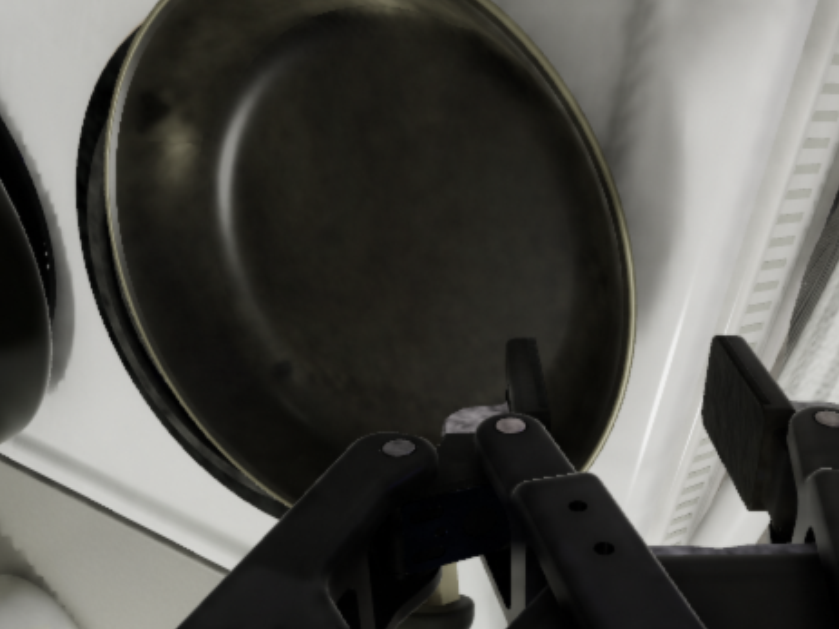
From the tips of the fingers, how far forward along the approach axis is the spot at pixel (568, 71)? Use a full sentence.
The forward distance from the fingertips along the approach axis to the spot at pixel (568, 71) is 4.3 in.

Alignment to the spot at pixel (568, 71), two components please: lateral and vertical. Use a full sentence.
Getting the TCP in line with the spot at pixel (568, 71) takes 0.1 in to the left and 2.0 in up.

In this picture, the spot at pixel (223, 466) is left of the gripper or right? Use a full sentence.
To grasp the spot at pixel (223, 466), the jaws have to slide left.

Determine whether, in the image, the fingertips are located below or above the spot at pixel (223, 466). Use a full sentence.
In the image, the fingertips are above the spot at pixel (223, 466).

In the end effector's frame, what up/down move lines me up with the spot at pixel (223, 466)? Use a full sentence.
In the gripper's frame, the vertical correction needed to align with the spot at pixel (223, 466) is 5.1 in down.

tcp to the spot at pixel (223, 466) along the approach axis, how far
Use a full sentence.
Counting only the direction the gripper points, the spot at pixel (223, 466) is ahead of the jaw tips by 6.7 in.

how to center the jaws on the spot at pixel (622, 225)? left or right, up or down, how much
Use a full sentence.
Aligning the claw with the spot at pixel (622, 225) in the gripper's own frame takes 0.2 in to the right and 0.8 in up.

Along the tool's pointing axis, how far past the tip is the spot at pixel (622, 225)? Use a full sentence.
Along where the gripper points, the separation between its tips and the spot at pixel (622, 225) is 1.7 in.

